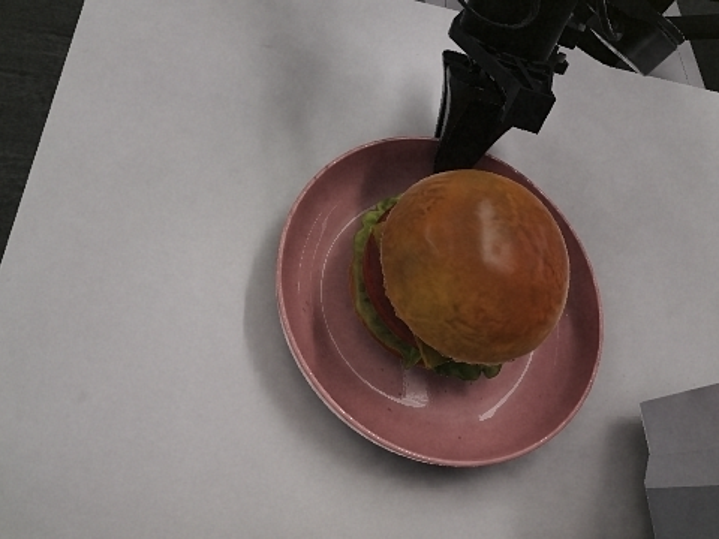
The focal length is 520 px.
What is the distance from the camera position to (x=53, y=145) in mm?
321

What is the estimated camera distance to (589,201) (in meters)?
0.417

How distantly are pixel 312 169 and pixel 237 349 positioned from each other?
135 mm

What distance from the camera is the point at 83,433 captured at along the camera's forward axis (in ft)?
0.867

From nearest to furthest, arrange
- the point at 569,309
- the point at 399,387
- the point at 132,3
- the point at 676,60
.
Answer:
the point at 399,387 → the point at 569,309 → the point at 132,3 → the point at 676,60

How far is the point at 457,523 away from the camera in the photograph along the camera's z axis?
29.2 centimetres

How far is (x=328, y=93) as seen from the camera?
1.288ft

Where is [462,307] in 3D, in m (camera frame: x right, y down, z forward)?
(0.047, 0.018, 0.242)

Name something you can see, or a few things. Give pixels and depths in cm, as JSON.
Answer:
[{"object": "burger", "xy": [474, 241], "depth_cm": 24.4}]

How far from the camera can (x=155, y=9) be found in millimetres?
383

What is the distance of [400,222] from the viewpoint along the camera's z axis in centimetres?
26.1

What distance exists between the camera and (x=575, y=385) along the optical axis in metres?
0.317

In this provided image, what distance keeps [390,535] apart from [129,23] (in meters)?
0.374

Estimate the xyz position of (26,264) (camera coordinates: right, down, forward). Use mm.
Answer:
(-182, -3, 290)

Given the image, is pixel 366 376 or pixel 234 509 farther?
pixel 366 376

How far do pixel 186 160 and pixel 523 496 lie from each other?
29.3cm

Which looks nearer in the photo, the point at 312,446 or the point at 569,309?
the point at 312,446

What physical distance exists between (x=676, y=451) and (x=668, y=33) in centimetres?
23.3
